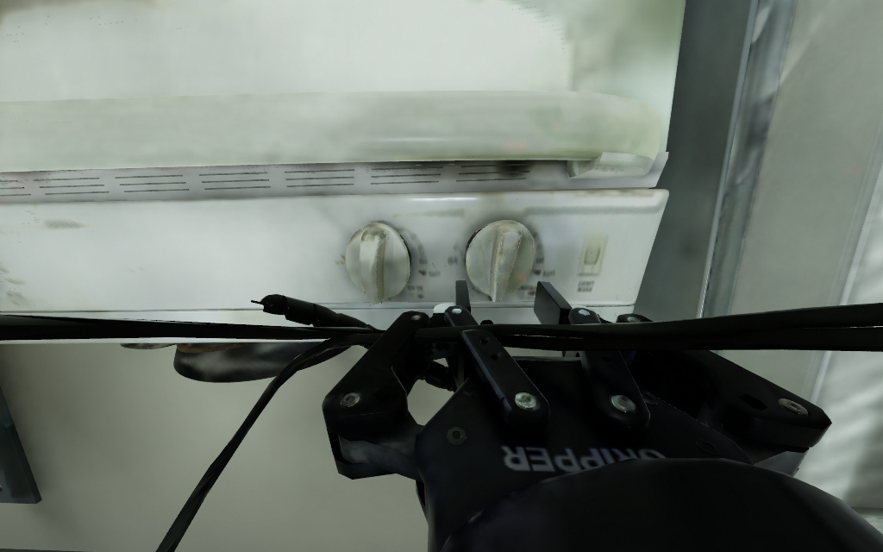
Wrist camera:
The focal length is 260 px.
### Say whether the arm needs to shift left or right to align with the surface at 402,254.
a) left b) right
a) left

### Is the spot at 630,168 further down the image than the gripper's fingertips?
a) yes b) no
b) no

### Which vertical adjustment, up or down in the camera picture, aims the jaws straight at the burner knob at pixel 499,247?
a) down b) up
b) up

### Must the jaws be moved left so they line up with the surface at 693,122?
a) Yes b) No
b) No

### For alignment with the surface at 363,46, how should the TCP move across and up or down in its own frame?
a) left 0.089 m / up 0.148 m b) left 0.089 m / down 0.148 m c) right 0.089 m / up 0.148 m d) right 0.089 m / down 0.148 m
a) left 0.089 m / up 0.148 m

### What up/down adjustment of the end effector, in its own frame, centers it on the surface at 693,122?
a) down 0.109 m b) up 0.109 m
b) up 0.109 m

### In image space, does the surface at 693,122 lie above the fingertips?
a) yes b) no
a) yes

